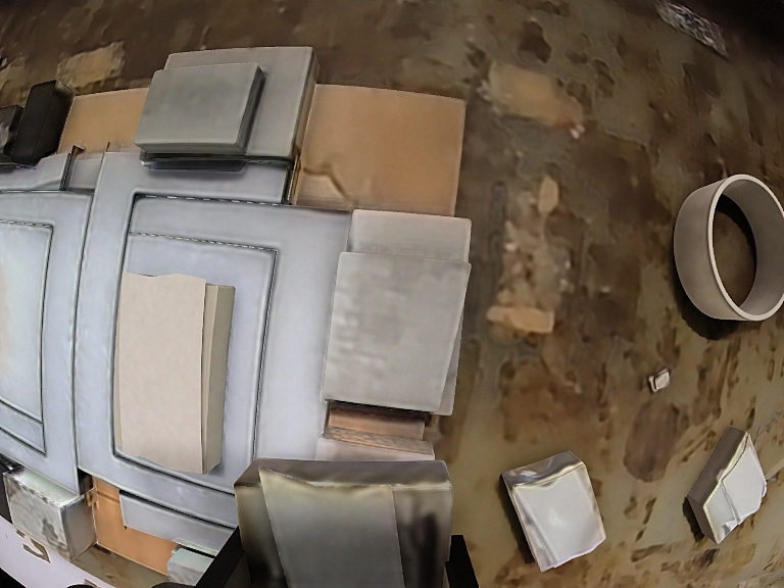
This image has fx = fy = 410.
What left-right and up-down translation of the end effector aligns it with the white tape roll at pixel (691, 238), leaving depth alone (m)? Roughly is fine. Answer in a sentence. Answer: Getting the TCP in line with the white tape roll takes 0.17 m to the right and 0.11 m up.
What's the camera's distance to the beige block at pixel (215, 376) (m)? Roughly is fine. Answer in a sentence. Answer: The estimated depth of the beige block at pixel (215, 376) from the camera is 0.15 m.
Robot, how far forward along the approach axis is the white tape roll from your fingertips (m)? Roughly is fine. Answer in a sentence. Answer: Counting only the direction the gripper points, the white tape roll is ahead of the jaw tips by 0.07 m.
